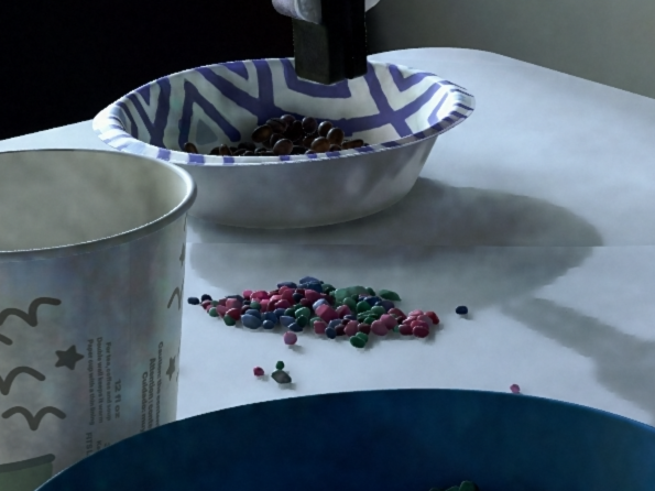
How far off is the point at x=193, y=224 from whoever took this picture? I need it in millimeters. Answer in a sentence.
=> The picture puts the point at x=193, y=224 at a depth of 1022 millimetres.
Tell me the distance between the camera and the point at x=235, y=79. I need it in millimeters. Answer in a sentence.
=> The point at x=235, y=79 has a depth from the camera of 1103 millimetres.
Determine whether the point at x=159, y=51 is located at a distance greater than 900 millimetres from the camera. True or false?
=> true
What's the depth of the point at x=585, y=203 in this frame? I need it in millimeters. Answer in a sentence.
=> The range from the camera to the point at x=585, y=203 is 1025 millimetres.
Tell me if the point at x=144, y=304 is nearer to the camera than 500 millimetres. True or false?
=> false
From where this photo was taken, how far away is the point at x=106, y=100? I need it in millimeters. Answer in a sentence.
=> The estimated depth of the point at x=106, y=100 from the camera is 1808 millimetres.
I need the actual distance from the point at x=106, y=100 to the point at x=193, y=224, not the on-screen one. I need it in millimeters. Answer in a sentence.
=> In the real scene, the point at x=106, y=100 and the point at x=193, y=224 are separated by 797 millimetres, point to point.
